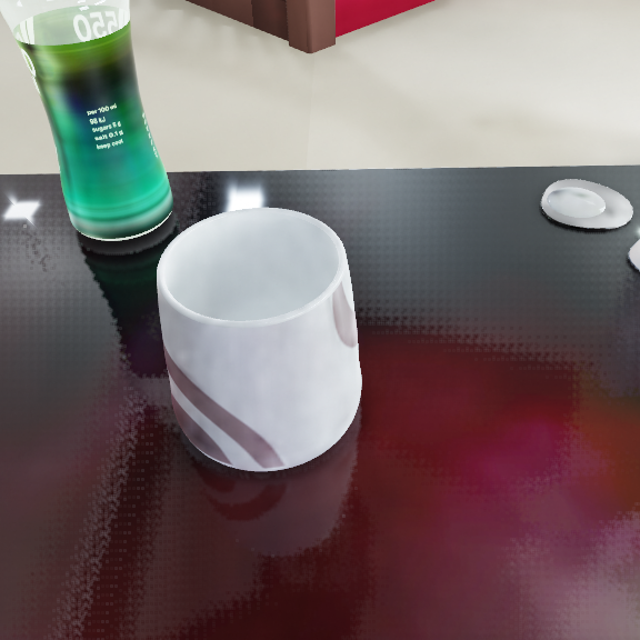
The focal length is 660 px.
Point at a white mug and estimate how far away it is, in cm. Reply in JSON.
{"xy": [250, 395], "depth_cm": 27.7}
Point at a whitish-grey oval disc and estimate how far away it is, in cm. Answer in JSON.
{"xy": [600, 200], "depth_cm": 46.1}
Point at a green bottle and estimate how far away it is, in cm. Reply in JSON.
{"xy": [120, 187], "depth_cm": 43.0}
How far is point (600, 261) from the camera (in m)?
0.42
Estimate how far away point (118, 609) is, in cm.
26.9
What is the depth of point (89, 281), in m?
0.43
